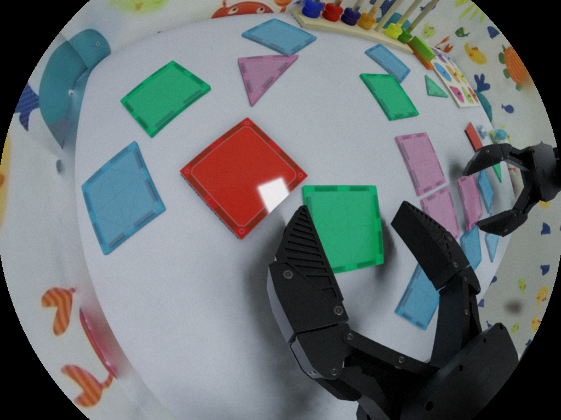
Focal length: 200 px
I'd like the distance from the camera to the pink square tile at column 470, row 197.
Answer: approximately 19.1 cm
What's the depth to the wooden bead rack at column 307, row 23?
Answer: approximately 19.3 cm
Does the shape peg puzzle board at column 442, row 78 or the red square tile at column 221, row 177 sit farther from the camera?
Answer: the shape peg puzzle board
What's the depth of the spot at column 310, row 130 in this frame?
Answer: approximately 17.3 cm
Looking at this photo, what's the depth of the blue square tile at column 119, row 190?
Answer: approximately 12.7 cm
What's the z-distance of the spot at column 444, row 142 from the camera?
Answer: approximately 22.2 cm
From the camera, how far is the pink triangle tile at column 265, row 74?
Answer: approximately 16.8 cm
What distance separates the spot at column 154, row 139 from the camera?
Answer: approximately 14.4 cm
